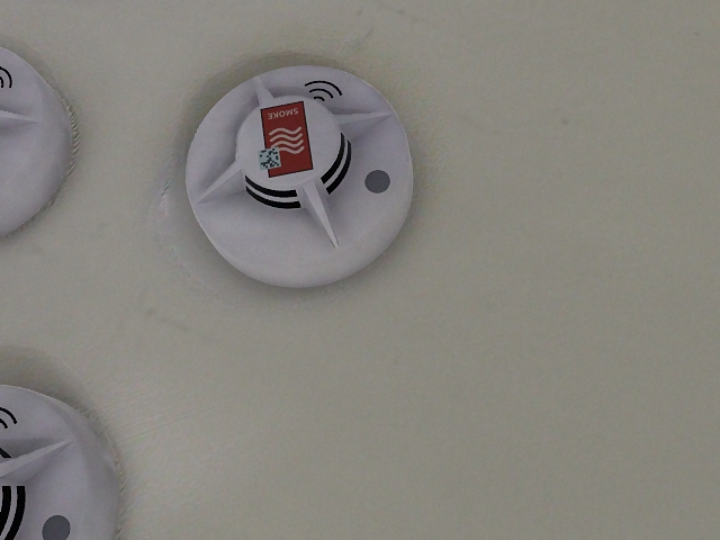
Query: Looking at this photo, what's the depth of the spot at (x=83, y=441)? Tell me briefly.
Result: I'd estimate 30.1 centimetres.
Query: What is the true 3D distance from the white smoke detector @ (x=287, y=192) to the spot at (x=83, y=441)? Tell me briefly.
Result: approx 12.3 centimetres
Query: From the camera, how far is the white smoke detector @ (x=287, y=192)? Tell me briefly.
Result: It's roughly 31.1 centimetres from the lens.
Query: Is distance camera to the spot at (x=42, y=489) smaller than 50 centimetres?
Result: Yes
Query: I want to know how far the spot at (x=99, y=534) is from the camera. Tell me briefly.
Result: Around 29.7 centimetres.
Query: Estimate the real-world distance between the spot at (x=394, y=138) and the spot at (x=42, y=489). Tell me briefly.
Result: Roughly 19.2 centimetres.
Query: How far from the camera would you say the spot at (x=294, y=201) is? Tell me briefly.
Result: I'd estimate 31.5 centimetres.
